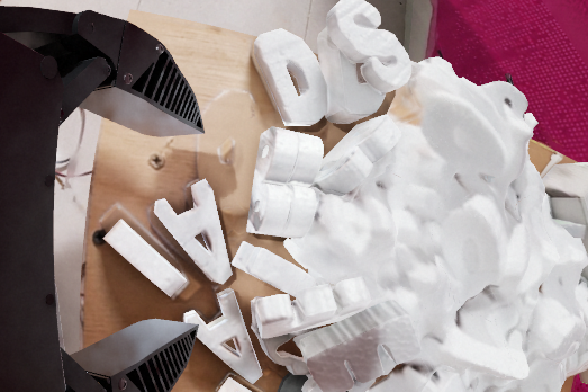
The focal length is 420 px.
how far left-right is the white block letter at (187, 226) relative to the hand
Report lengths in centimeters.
Left by 1.9 centimeters
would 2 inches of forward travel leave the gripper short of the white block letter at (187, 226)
Nope
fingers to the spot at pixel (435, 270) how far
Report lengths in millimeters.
133 millimeters
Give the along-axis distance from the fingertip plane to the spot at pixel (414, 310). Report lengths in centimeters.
6.3 centimeters
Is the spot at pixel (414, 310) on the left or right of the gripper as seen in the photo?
Right
